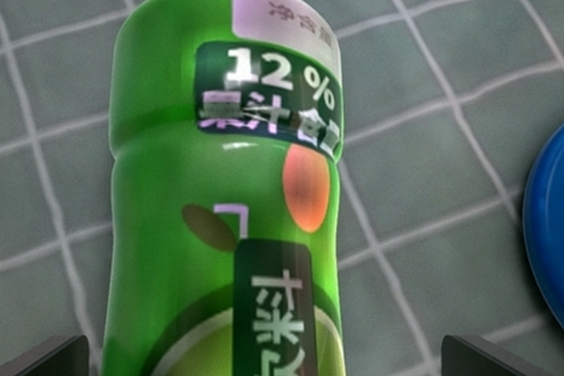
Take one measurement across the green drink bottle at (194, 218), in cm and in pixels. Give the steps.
Actual span ≈ 5.3 cm
Endpoints: (112, 218), (337, 218)
Span in the image = 337 − 112 = 225 px
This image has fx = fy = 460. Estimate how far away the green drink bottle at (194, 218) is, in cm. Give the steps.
Distance = focal length × actual span ÷ span in the image = 460 × 5.3 ÷ 225 = 10.8 cm
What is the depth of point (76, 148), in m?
0.16
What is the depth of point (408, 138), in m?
0.17
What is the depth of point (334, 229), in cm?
11.5
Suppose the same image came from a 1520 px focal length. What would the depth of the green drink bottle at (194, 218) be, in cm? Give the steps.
Distance = focal length × actual span ÷ span in the image = 1520 × 5.3 ÷ 225 = 35.8 cm
